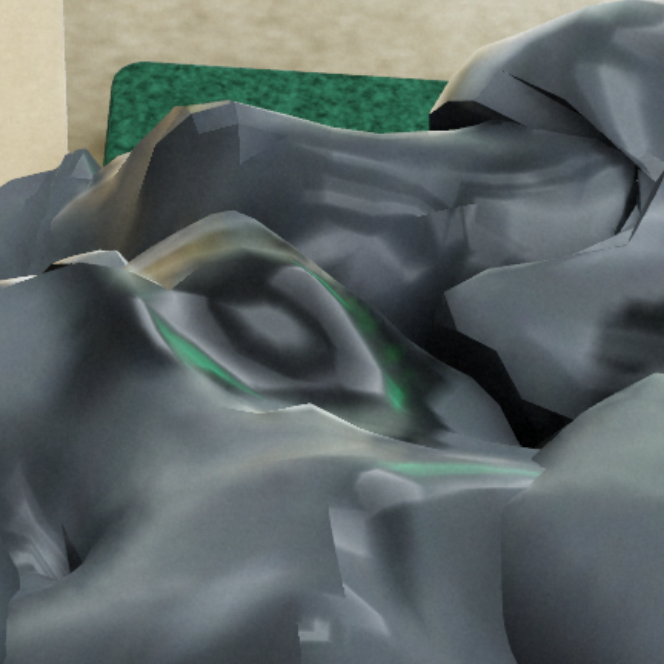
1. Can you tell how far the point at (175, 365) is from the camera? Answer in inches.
39 inches
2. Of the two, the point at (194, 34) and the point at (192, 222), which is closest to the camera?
the point at (192, 222)
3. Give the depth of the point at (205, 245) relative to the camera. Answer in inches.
41 inches
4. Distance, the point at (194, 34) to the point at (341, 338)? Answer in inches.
11 inches
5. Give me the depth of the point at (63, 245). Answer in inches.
45 inches
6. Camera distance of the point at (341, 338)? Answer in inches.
40 inches
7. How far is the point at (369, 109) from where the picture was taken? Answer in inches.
48 inches
